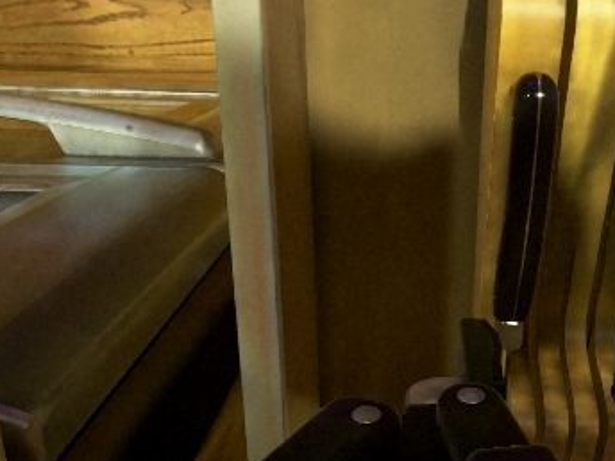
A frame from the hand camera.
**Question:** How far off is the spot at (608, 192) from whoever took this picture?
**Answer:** 22.9 centimeters

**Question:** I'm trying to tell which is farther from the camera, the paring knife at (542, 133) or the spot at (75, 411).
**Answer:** The spot at (75, 411)

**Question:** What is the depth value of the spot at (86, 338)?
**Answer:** 26.5 centimeters

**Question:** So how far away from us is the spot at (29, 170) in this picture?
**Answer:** 47.6 centimeters

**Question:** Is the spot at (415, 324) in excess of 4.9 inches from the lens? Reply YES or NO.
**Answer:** YES

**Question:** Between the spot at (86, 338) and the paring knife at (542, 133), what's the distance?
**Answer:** 17.4 centimeters

